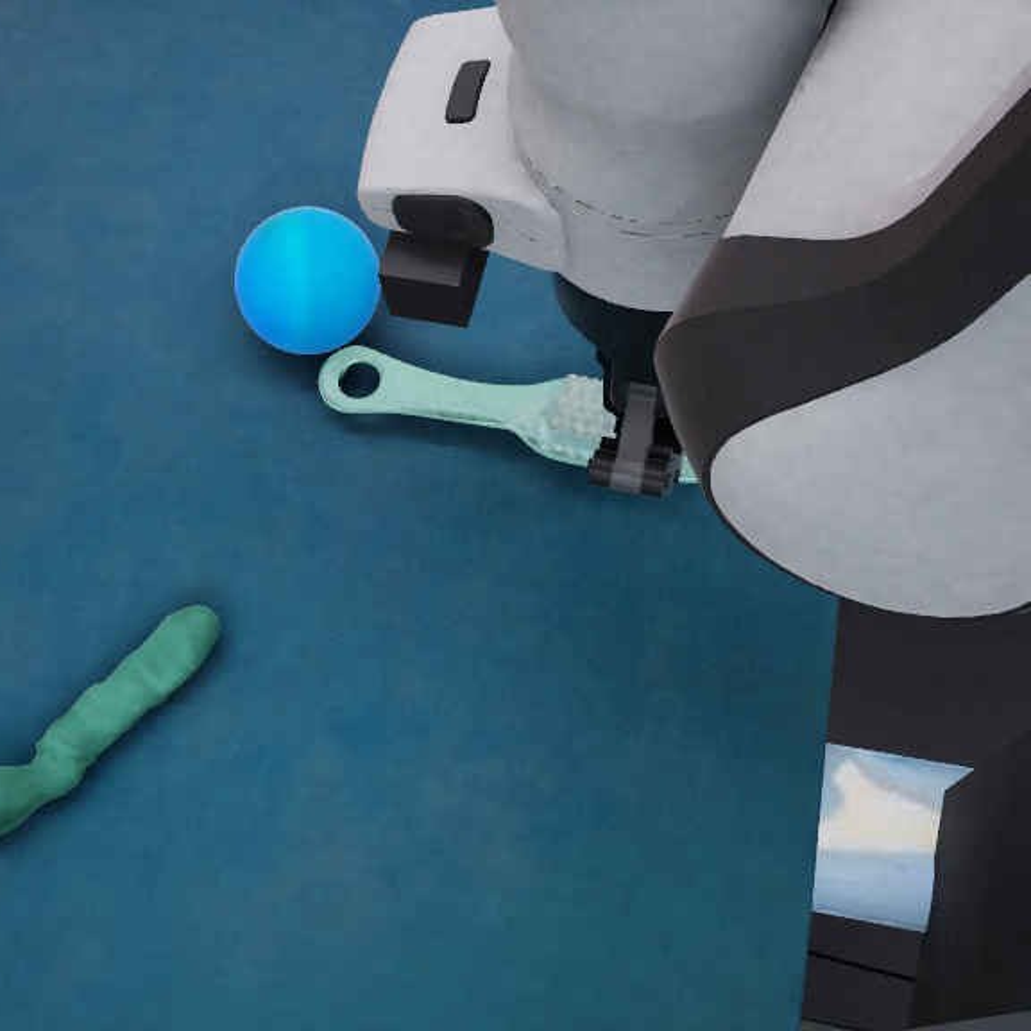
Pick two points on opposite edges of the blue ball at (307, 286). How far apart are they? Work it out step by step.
Actual span ≈ 6.0 cm
Opposite edges: (307, 207), (307, 353)
Apparent span = 353 − 207 = 146 px
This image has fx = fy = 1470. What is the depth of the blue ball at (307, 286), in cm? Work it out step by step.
Distance from the camera = focal length × actual span ÷ apparent span = 1470 × 6.0 ÷ 146 = 60.4 cm
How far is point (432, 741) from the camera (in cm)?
57.8
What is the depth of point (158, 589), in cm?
61.4
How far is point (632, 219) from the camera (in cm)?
37.1
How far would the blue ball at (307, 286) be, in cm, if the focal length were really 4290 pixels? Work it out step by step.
Distance from the camera = focal length × actual span ÷ apparent span = 4290 × 6.0 ÷ 146 = 176.3 cm
